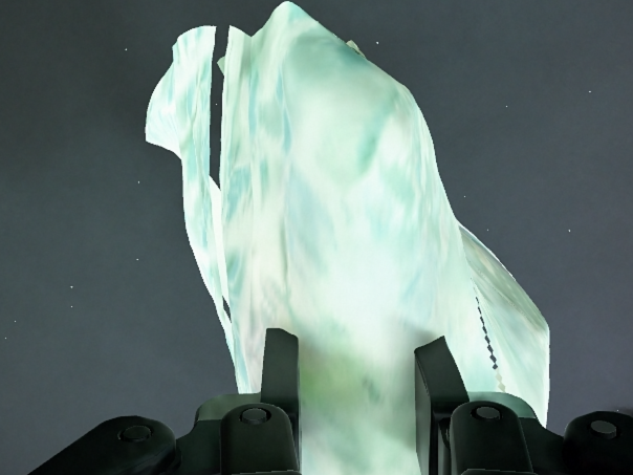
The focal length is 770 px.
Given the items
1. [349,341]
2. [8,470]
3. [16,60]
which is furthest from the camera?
[8,470]

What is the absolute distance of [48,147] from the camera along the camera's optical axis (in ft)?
1.13

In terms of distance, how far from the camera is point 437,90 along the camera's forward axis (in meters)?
0.42

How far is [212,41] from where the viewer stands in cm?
22.8

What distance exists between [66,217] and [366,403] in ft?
0.79

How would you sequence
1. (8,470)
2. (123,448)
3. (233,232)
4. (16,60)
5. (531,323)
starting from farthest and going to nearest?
(8,470), (16,60), (531,323), (233,232), (123,448)

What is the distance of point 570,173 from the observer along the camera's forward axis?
48.1 centimetres

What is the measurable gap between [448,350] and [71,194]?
0.24m

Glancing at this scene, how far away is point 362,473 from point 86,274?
24.4 centimetres

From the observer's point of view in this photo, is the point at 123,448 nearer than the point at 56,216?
Yes

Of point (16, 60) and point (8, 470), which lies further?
point (8, 470)

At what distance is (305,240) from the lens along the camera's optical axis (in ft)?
0.53

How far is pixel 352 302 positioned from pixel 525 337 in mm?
78

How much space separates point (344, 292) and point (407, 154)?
0.102 ft

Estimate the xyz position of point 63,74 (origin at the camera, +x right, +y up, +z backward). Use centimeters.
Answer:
(-11.1, 7.1, -33.9)

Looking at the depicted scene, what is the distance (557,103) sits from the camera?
460 mm

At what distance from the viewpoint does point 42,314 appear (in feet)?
1.20

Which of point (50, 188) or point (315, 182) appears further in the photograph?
point (50, 188)

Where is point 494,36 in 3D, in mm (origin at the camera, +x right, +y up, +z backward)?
(98, 111, -428)

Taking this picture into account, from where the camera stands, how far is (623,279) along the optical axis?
530 millimetres

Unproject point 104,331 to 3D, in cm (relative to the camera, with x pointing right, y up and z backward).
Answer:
(-10.5, -4.7, -38.2)

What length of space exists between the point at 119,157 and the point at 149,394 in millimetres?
127

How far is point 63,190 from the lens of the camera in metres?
0.35
